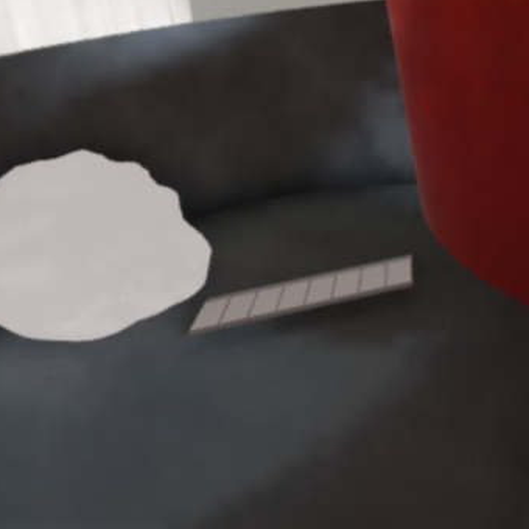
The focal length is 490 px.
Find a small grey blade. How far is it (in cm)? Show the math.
Position in the image: (369, 283)
Opposite edges: (196, 317), (412, 269)
Size in pixels = √((412 − 196)² + (317 − 269)²) = 221 px
Physical size ≈ 4.0 cm
Distance = focal length × physical size / size in pixels = 490 × 4.0 / 221 = 8.9 cm
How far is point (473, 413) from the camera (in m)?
0.064
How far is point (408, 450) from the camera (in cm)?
6.1
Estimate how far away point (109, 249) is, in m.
0.081
